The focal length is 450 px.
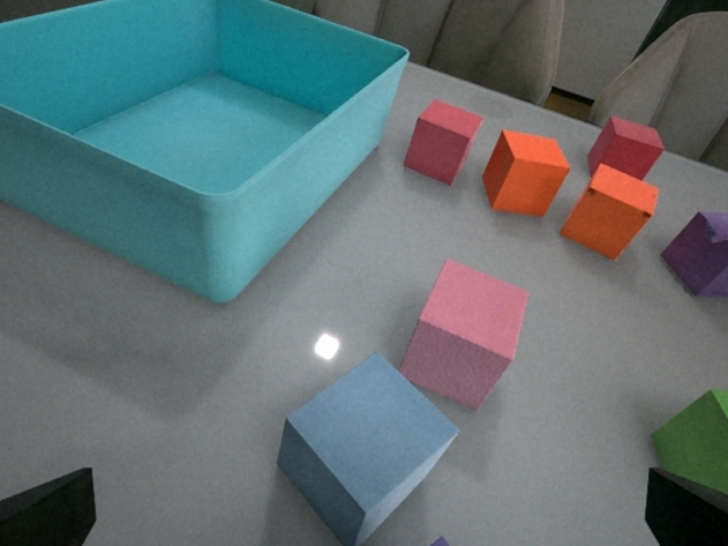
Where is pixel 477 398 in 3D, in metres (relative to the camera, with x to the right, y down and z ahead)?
(0.073, 0.081, 0.287)

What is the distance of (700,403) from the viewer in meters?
0.27

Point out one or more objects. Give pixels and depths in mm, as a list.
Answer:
- red block (447,144): 461 mm
- blue block (332,450): 200 mm
- orange block (597,229): 436 mm
- pink block (452,315): 270 mm

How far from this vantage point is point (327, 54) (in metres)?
0.50

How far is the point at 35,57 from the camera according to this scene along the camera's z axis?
0.37 metres

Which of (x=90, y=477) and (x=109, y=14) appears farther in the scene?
(x=109, y=14)

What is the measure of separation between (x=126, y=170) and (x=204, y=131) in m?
0.23

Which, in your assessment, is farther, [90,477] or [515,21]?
[515,21]

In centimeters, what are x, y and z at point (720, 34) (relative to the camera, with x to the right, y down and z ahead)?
(59.6, -39.9, 75.0)

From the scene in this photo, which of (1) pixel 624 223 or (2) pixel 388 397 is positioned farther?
(1) pixel 624 223

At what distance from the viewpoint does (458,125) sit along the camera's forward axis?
46.2 centimetres

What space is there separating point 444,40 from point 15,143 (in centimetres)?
84.2

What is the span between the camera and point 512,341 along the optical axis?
0.866 ft

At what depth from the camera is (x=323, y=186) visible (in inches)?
15.58

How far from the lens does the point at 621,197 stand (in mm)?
413

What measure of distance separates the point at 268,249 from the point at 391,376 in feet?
0.51

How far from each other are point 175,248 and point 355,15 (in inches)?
29.29

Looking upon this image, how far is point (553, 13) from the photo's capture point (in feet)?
2.47
